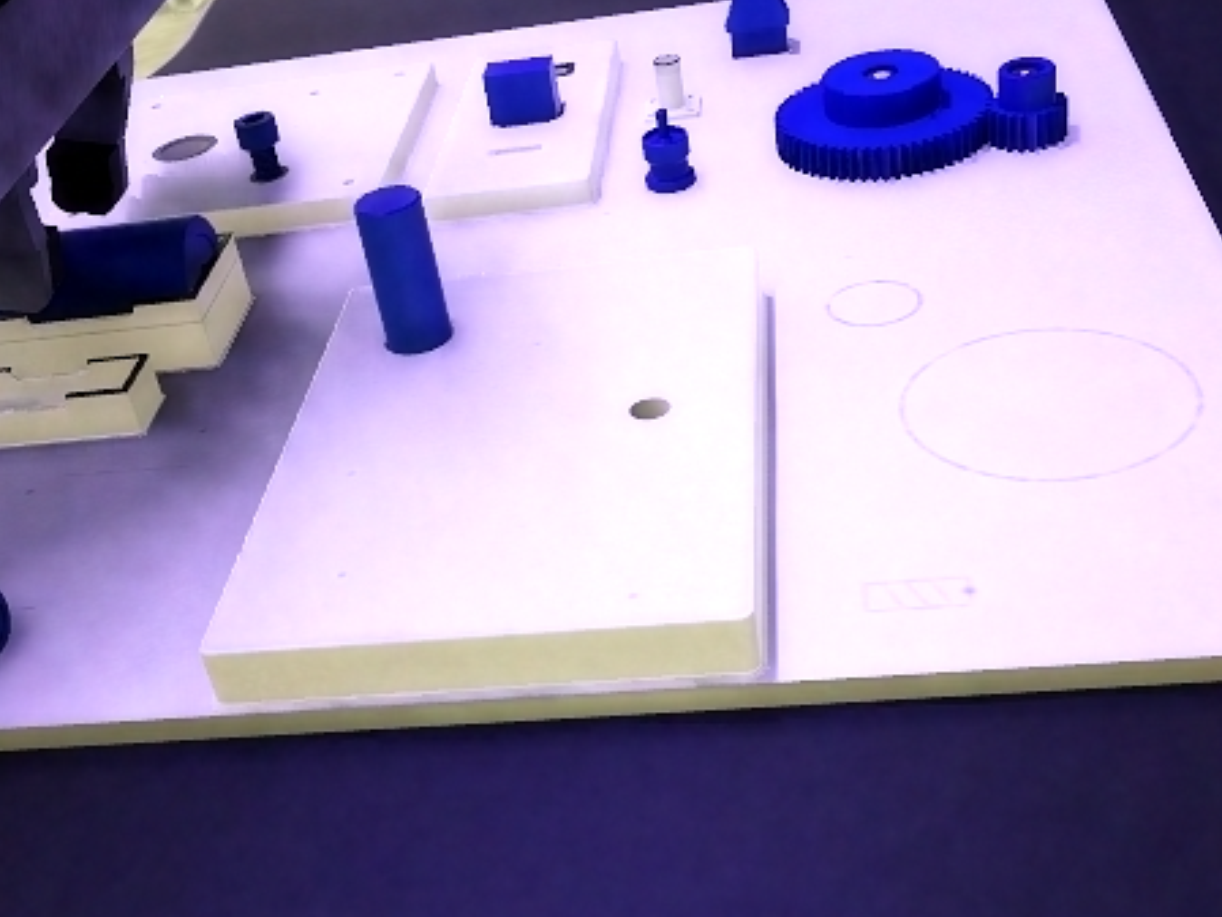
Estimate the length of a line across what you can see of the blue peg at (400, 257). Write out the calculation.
Physical size ≈ 4.0 cm
Endpoints: (383, 188), (424, 353)
Size in the image = √((424 − 383)² + (353 − 188)²) = 170 px
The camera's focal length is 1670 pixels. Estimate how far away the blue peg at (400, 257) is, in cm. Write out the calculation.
Distance = focal length × physical size / size in the image = 1670 × 4.0 / 170 = 39.3 cm
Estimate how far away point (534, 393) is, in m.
0.375
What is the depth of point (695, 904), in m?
0.272
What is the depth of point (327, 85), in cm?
58.3
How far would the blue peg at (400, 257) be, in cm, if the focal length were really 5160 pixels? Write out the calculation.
Distance = focal length × physical size / size in the image = 5160 × 4.0 / 170 = 121.4 cm
